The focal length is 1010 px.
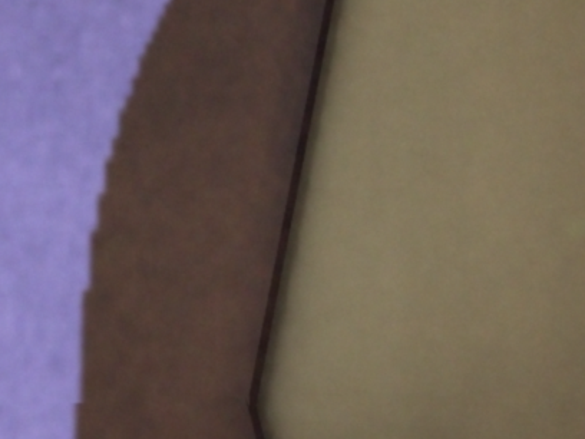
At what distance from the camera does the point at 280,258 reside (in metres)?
0.144

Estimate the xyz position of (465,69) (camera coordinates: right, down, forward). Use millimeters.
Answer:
(27, -23, 158)

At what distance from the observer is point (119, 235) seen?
144 millimetres

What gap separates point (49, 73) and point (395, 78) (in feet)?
0.173

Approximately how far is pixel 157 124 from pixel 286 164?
2.0 centimetres

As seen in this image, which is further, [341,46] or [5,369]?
[341,46]

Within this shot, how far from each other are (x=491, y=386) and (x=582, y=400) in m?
0.013

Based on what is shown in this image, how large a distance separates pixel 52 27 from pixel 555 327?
0.087m

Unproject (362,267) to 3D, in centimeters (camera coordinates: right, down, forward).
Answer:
(1.0, 0.7, 14.8)

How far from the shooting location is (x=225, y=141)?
0.486 ft

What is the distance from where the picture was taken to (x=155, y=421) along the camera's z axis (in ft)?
0.447

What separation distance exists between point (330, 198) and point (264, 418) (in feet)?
0.111

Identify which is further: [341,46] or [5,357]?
[341,46]

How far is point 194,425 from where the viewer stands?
0.447ft

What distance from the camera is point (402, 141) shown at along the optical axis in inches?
6.07

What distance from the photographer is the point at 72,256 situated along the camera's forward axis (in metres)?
0.143

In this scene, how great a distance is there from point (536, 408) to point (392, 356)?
0.84 inches

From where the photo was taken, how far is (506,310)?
0.147m

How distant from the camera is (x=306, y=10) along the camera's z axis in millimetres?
155

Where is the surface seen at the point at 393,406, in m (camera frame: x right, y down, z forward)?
(0.014, 0.026, 0.142)
